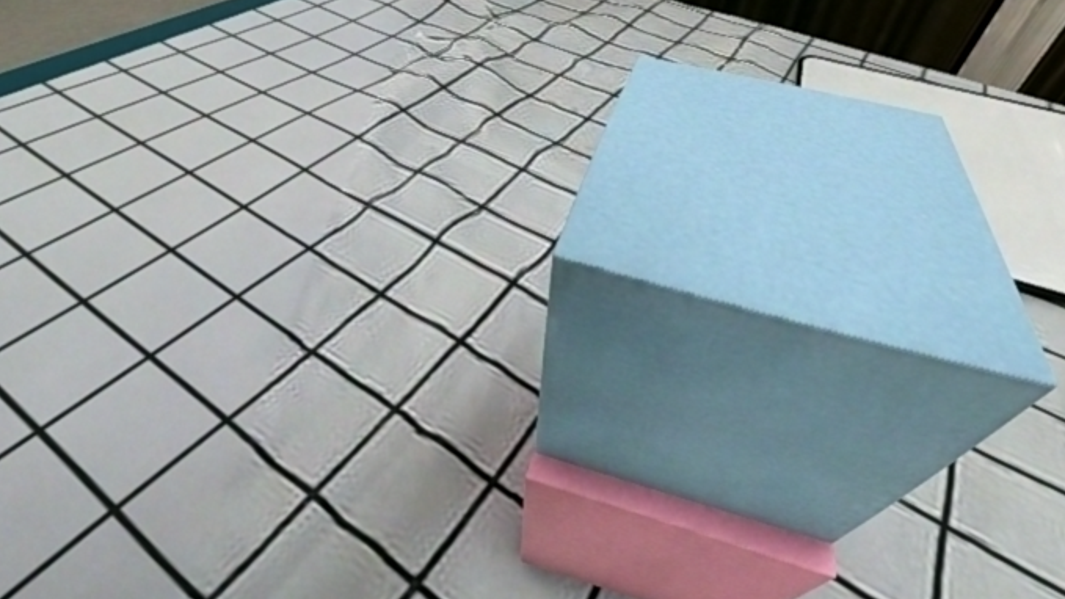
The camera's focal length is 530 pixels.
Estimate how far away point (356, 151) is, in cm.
31.4
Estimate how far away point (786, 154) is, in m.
0.103
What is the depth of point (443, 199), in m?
0.294
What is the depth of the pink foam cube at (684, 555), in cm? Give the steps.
True size ≈ 7.1 cm
Edge pixels: (524, 505), (805, 594)
Size in pixels = √((805 - 524)² + (594 - 505)²) = 295 px
Depth = focal length · true size / size in pixels = 530 · 7.1 / 295 = 12.8 cm
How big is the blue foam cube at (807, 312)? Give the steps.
True size ≈ 7.0 cm
Edge pixels: (552, 261), (1049, 362)
Size in pixels = √((1049 - 552)² + (362 - 261)²) = 507 px
